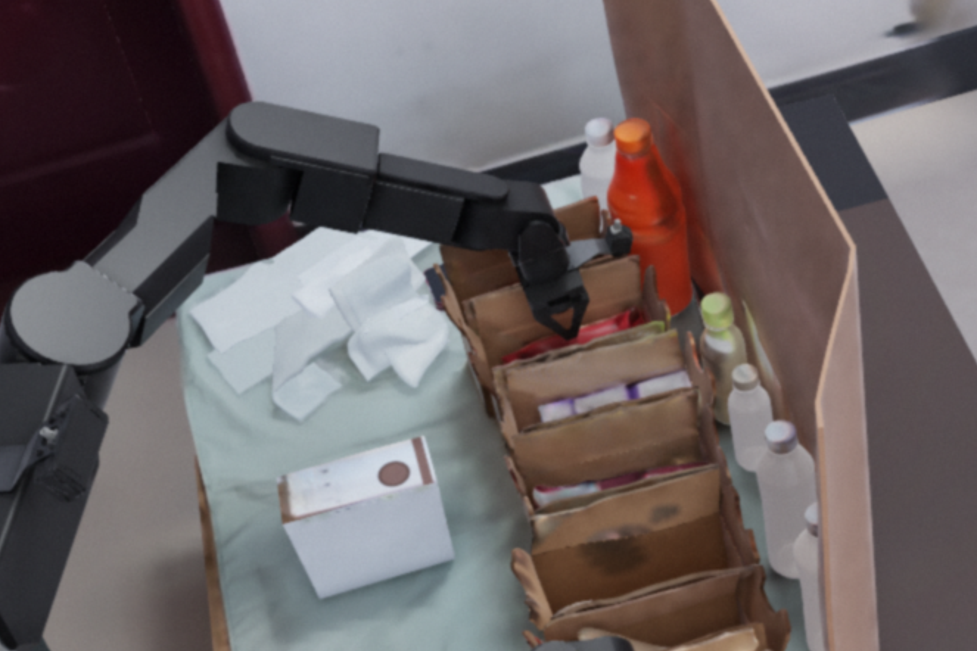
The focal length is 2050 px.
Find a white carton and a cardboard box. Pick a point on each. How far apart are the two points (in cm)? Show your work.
White carton: pixel (394, 495), depth ≈ 230.9 cm
Cardboard box: pixel (526, 417), depth ≈ 240.4 cm
Gap in the image plane ≈ 16.9 cm
Depth gap = 240.4 - 230.9 = 9.5 cm
Straight-line distance = √(gap in the image plane² + depth gap²) = √(16.9² + 9.5²) = 19.4 cm
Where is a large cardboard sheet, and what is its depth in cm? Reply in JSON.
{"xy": [758, 186], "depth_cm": 214.1}
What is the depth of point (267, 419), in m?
2.63
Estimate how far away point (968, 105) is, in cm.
362.8
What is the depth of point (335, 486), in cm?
232.8
